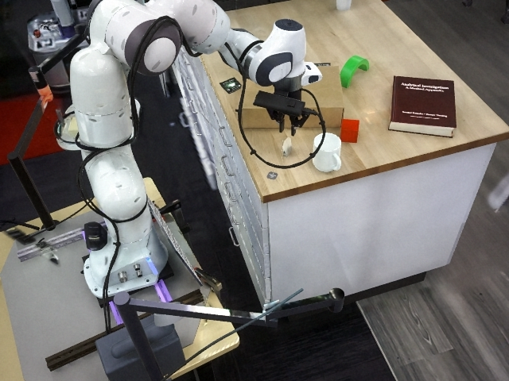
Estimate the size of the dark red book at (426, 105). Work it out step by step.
Real size ≈ 19.8 cm
Opposite edges: (391, 102), (455, 109)
Size in pixels = √((455 − 391)² + (109 − 102)²) = 64 px
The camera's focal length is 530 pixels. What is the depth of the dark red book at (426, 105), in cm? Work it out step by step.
Distance = focal length × real size / size in pixels = 530 × 19.8 / 64 = 164.0 cm
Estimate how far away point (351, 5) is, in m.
2.20
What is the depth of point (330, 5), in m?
2.21
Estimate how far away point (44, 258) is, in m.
1.49
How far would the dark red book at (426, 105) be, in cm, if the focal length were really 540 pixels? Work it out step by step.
Distance = focal length × real size / size in pixels = 540 × 19.8 / 64 = 167.1 cm
